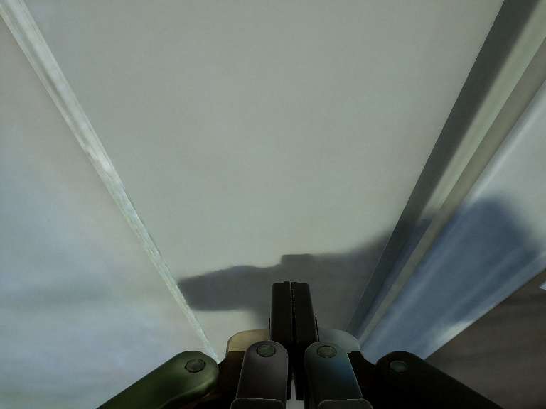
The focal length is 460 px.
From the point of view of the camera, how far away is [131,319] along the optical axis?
1.009 feet

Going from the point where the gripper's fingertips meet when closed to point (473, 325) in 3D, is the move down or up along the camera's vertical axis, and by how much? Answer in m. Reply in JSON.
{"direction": "down", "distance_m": 0.050}

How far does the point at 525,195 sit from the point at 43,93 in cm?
15.1

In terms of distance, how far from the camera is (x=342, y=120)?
12.7 cm

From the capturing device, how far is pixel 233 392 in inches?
4.67

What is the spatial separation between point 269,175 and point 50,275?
0.482 ft

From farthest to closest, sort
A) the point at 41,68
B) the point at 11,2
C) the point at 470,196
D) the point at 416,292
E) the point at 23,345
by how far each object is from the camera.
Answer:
the point at 23,345
the point at 416,292
the point at 470,196
the point at 41,68
the point at 11,2

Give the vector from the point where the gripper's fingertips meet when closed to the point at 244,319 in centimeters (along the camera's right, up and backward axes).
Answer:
(-2.4, -3.3, -11.4)

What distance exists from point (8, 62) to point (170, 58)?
0.045 metres

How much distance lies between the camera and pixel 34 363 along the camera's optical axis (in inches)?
15.33

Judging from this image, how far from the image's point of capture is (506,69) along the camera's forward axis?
11.3 cm

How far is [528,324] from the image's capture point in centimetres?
34.3

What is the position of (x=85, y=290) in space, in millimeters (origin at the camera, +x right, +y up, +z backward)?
(-103, -47, -254)

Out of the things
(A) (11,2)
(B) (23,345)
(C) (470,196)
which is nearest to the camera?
(A) (11,2)

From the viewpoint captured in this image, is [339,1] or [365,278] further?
[365,278]

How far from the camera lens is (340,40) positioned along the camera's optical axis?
0.103 metres

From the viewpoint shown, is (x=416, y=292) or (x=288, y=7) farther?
(x=416, y=292)

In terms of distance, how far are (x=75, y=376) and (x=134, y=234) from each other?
12.52 inches

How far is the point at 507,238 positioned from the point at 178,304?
19.2 cm

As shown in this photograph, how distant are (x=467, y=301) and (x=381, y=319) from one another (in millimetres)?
55

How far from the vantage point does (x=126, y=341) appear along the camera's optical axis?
0.353 m

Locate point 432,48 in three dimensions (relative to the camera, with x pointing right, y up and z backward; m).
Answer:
(0.037, 0.036, -0.108)

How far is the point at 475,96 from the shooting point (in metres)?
0.128

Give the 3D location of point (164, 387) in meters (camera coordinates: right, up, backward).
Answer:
(-0.026, -0.044, -0.112)

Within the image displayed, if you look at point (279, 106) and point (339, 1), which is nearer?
point (339, 1)

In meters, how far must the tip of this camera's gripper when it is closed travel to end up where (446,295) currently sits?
0.108

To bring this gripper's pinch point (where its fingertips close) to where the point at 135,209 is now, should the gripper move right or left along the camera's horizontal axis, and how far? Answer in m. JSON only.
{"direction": "left", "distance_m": 0.054}
